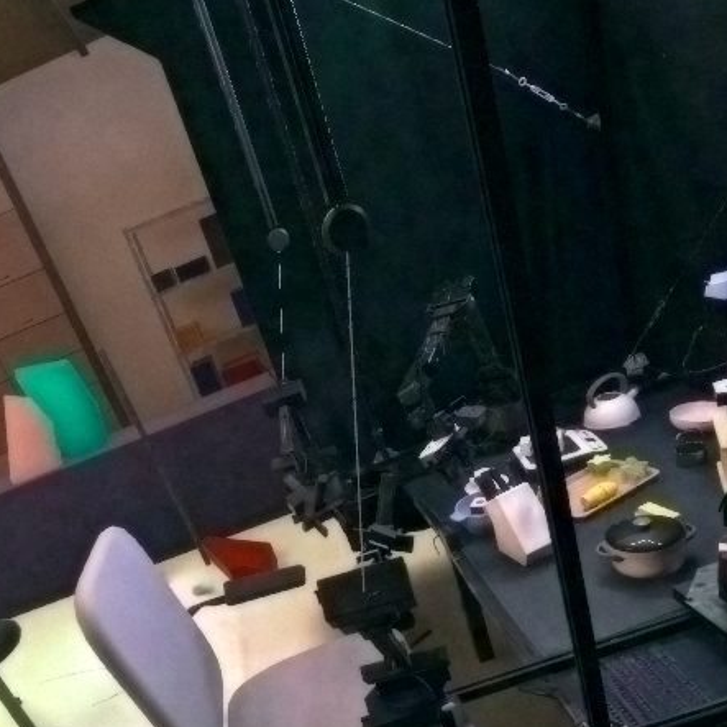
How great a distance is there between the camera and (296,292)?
184.2 cm

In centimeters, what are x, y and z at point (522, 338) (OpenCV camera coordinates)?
(14.0, -0.9, 64.3)

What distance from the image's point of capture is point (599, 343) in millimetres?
2001

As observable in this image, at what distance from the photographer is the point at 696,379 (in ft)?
5.840

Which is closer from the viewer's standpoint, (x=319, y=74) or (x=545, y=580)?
(x=545, y=580)

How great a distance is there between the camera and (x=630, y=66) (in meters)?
1.775

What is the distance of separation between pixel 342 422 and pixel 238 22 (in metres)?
0.985

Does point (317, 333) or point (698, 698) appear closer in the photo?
point (698, 698)

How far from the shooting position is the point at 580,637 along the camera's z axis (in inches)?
28.06

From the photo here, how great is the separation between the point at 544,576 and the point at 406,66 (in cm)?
125.7

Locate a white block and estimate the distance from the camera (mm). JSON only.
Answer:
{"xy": [522, 512], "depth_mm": 1221}

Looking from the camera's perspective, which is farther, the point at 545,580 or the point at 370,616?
the point at 545,580

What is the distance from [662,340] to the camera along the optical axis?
190.2cm

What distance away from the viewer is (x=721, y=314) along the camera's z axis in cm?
80.5

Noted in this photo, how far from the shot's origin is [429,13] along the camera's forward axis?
179.1cm

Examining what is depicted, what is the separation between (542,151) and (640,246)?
0.347 meters

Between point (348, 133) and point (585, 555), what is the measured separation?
114.9cm

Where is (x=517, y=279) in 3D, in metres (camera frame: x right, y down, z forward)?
(0.131, -0.060, 0.640)
